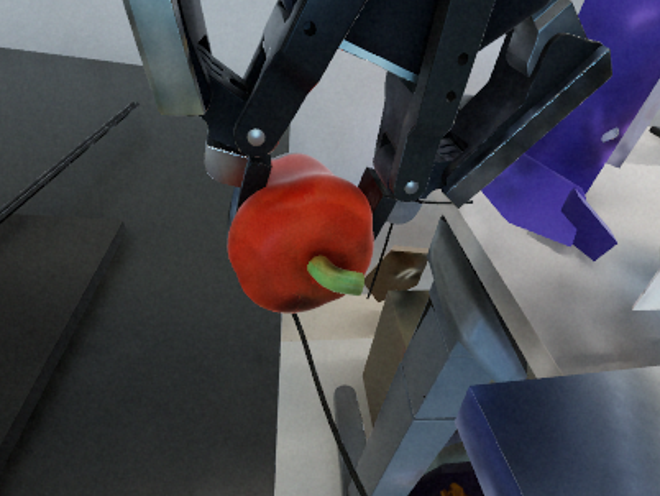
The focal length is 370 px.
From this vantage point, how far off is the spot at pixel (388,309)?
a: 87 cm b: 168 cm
a
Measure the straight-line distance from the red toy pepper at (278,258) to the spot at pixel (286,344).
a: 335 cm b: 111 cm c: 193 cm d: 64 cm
b
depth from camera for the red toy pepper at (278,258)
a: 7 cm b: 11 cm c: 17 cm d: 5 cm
b
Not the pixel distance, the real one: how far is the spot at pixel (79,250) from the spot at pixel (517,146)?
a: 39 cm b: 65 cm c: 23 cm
a
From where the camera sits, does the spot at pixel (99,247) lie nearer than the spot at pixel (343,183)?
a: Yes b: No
b
